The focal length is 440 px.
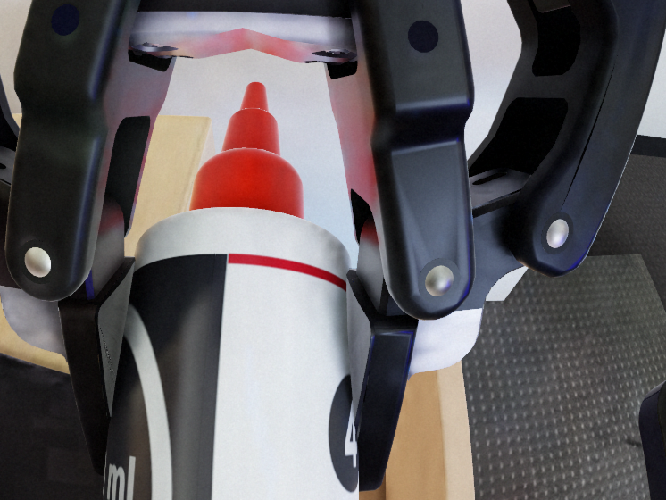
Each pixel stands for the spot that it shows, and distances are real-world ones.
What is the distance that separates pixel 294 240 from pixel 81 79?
0.128ft

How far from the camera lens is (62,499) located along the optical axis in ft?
0.313

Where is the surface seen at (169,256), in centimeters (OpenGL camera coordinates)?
(-2.5, -0.1, -6.3)

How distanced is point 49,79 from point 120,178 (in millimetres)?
31

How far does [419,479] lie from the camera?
0.191 meters

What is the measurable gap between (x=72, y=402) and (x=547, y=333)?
1104 mm

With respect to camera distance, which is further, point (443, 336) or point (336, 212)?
point (336, 212)

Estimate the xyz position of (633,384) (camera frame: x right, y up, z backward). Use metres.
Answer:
(0.782, -0.377, -0.928)

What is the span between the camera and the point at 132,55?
6.1 cm

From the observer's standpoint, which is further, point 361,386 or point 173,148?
point 173,148

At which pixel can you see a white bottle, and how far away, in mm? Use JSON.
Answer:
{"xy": [278, 447], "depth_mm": 52}

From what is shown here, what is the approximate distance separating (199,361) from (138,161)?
3.4cm

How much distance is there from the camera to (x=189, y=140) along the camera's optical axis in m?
0.192

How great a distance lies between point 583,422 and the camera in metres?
0.871

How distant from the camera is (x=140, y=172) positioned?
6.7 centimetres

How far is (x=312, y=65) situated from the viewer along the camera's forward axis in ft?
1.746

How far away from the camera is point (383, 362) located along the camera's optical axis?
6.1cm

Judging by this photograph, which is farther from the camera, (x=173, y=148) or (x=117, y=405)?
(x=173, y=148)
